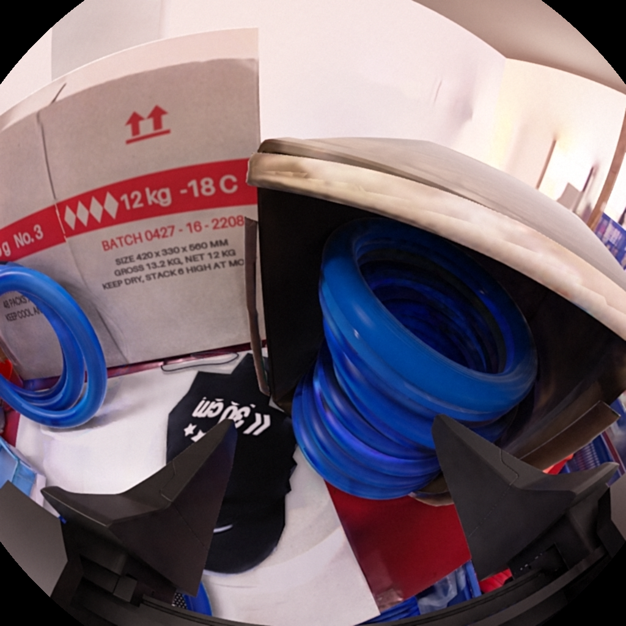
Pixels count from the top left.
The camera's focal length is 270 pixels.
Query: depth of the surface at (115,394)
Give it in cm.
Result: I'd estimate 39.3 centimetres.
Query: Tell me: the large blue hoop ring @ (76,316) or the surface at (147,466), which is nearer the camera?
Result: The large blue hoop ring @ (76,316) is closest.
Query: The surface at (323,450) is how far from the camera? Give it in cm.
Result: Somewhere near 34.7 centimetres.
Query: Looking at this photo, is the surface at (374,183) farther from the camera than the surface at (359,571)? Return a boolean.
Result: False
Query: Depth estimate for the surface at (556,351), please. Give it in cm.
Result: I'd say 27.0 centimetres.
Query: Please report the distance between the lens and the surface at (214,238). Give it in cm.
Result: 36.4 centimetres from the camera.
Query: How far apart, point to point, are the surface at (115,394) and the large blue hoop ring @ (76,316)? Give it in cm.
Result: It's about 19.6 centimetres.
